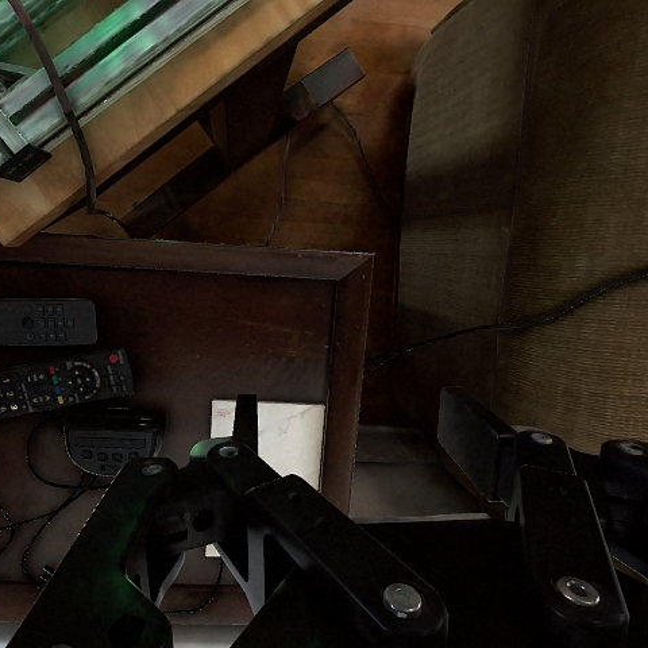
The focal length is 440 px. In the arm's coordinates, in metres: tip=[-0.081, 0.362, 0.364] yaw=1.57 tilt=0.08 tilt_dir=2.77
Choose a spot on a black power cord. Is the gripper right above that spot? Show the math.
Black power cord: pixel (579, 300)
Going straight down, the gripper lands at: (275, 304)
Gap right in the image ≈ 0.313 m
Gap up in the image ≈ -0.001 m
Image right, in the arm's axes = (cos(yaw), sin(yaw)) = (cos(1.57), sin(1.57)) = (0.001, 1.000)
Image up, in the arm's axes = (-sin(yaw), cos(yaw)) = (-1.000, 0.001)
Move = gap right × image right + gap up × image up = 0.313 × (0.001, 1.000) + (-0.001) × (-1.000, 0.001) = (0.001, 0.313) m
Goal = tip + move = (-0.081, 0.362) + (0.001, 0.313) = (-0.080, 0.675) m
Length of the move = √(0.001² + 0.313²) = 0.313 m
Lined up (within 0.02 m)? 0.313 ≥ 0.02, so no
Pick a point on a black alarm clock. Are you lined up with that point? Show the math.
Black alarm clock: pixel (97, 447)
Going straight down, the gripper lands at: (275, 304)
Gap right in the image ≈ -0.185 m
Gap up in the image ≈ -0.134 m
Image right, in the arm's axes = (cos(yaw), sin(yaw)) = (cos(1.57), sin(1.57)) = (0.001, 1.000)
Image up, in the arm's axes = (-sin(yaw), cos(yaw)) = (-1.000, 0.001)
Move = gap right × image right + gap up × image up = -0.185 × (0.001, 1.000) + (-0.134) × (-1.000, 0.001) = (0.134, -0.185) m
Goal = tip + move = (-0.081, 0.362) + (0.134, -0.185) = (0.053, 0.177) m
Length of the move = √(0.134² + (-0.185)²) = 0.228 m
Lined up (within 0.02 m)? 0.228 ≥ 0.02, so no
